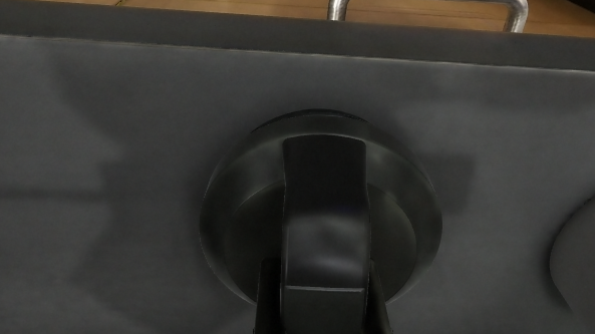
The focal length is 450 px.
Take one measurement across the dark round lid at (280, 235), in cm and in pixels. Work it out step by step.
True span ≈ 6.8 cm
Edges: (204, 193), (395, 300)
Span in pixels = √((395 - 204)² + (300 - 193)²) = 219 px
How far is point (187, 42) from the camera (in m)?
0.143
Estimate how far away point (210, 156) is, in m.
0.160
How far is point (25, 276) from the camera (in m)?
0.187
